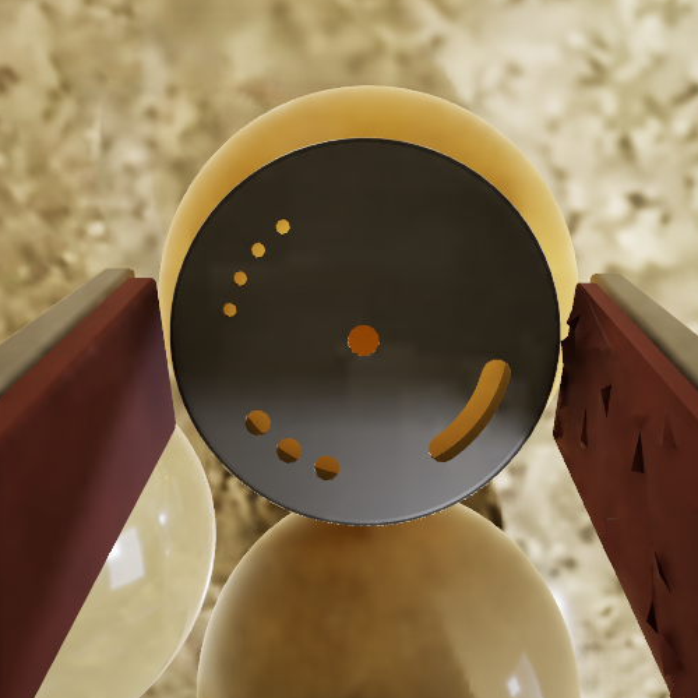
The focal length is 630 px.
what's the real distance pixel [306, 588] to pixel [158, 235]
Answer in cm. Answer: 9.8 centimetres.
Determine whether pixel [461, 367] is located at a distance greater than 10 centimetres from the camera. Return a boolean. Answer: False
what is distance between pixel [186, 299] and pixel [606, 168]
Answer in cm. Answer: 13.0 centimetres.
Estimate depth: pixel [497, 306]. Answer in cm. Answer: 6.5 centimetres.
